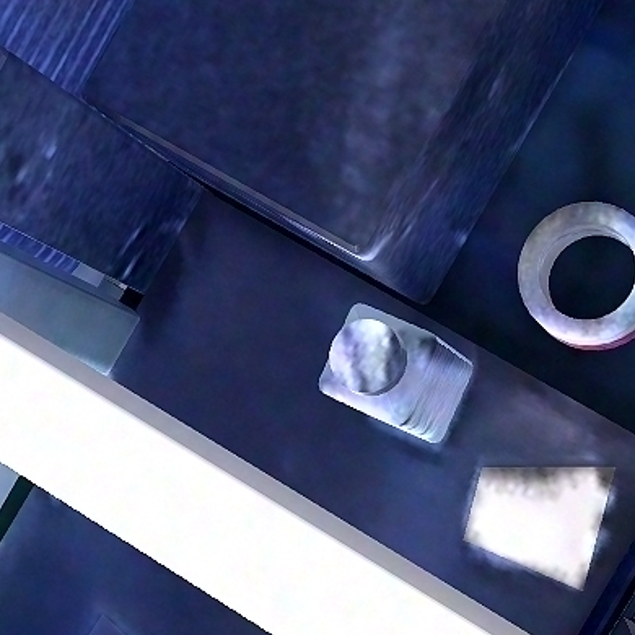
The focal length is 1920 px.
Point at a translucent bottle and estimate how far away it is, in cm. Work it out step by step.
Pixel: (394, 386)
Edges: (375, 418), (416, 325)
Size in pixels = √((416 − 375)² + (418 − 325)²) = 102 px
Physical size ≈ 5.5 cm
Distance = focal length × physical size ÷ size in pixels = 1920 × 5.5 ÷ 102 = 103.5 cm
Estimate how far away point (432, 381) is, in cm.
106.3
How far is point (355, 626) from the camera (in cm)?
65.9
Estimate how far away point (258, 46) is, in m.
1.04
